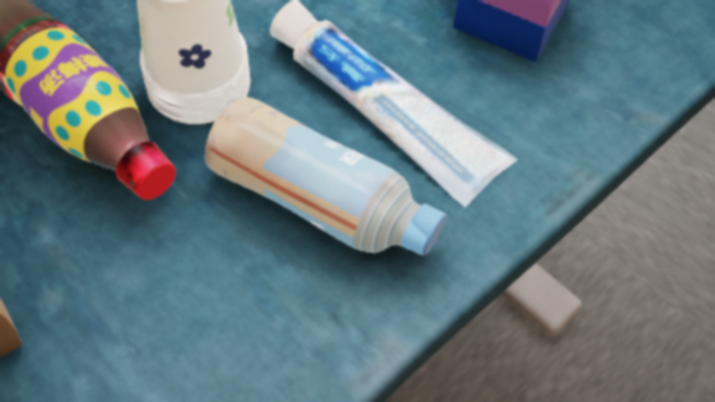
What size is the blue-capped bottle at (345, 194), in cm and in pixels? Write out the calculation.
Actual size: about 15.3 cm
Opposite edges: (212, 126), (424, 234)
Apparent size = sqrt((424 - 212)^2 + (234 - 126)^2) = 238 px
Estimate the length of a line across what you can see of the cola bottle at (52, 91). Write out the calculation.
Actual size: about 6.2 cm
Opposite edges: (29, 115), (94, 50)
Apparent size = sqrt((94 - 29)^2 + (115 - 50)^2) = 92 px
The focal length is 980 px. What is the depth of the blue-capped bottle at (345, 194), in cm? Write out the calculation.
Distance = focal length * actual size / apparent size = 980 * 15.3 / 238 = 63.0 cm
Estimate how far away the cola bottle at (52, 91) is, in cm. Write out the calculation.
Distance = focal length * actual size / apparent size = 980 * 6.2 / 92 = 66.0 cm
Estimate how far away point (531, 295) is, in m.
1.433
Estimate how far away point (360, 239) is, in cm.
60.9
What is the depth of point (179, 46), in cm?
63.3
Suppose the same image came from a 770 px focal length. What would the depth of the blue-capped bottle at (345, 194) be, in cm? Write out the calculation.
Distance = focal length * actual size / apparent size = 770 * 15.3 / 238 = 49.5 cm
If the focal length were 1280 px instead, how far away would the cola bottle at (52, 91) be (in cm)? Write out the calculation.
Distance = focal length * actual size / apparent size = 1280 * 6.2 / 92 = 86.3 cm
